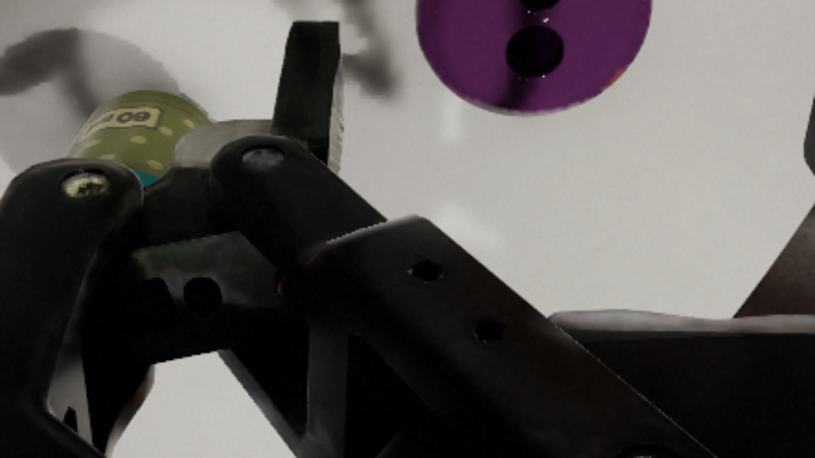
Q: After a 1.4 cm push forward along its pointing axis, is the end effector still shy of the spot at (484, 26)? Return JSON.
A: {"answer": true}
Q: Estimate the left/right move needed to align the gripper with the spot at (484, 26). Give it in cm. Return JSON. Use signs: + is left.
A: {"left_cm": 0.9}
